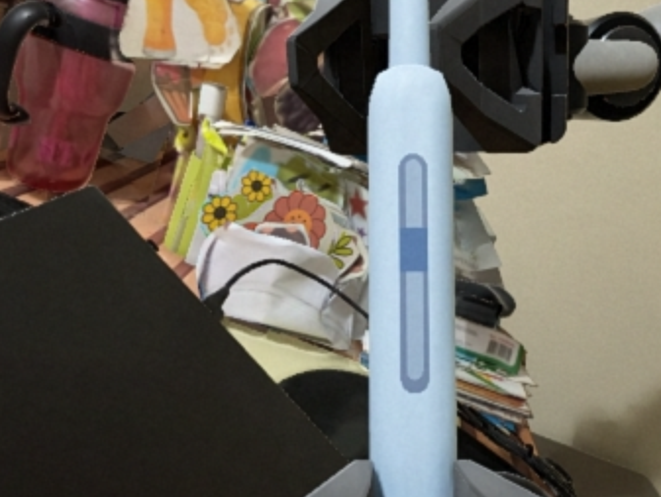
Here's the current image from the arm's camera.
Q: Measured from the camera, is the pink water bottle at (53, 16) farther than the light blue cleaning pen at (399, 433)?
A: yes
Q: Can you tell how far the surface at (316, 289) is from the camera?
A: 42.2 cm
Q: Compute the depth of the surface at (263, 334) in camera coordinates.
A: 44.8 cm
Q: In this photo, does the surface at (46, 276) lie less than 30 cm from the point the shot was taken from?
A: yes
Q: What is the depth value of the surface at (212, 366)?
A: 24.0 cm
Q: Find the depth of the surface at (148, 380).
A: 20.5 cm
